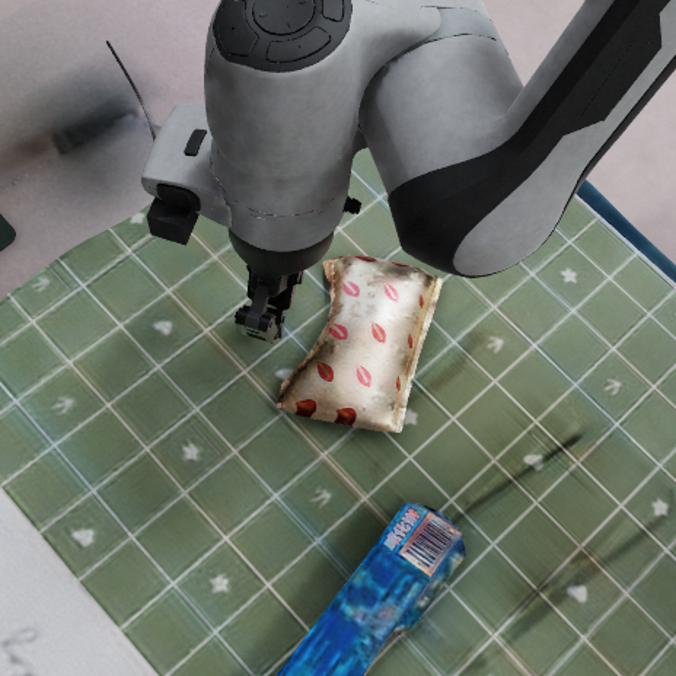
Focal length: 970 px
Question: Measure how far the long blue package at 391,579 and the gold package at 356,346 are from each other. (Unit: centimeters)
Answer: 19.2 cm

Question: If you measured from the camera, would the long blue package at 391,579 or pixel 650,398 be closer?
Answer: The long blue package at 391,579

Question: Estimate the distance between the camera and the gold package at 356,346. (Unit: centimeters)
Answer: 79.6 cm

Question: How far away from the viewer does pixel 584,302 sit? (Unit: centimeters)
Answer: 85.5 cm

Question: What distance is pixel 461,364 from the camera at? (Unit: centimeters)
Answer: 82.3 cm

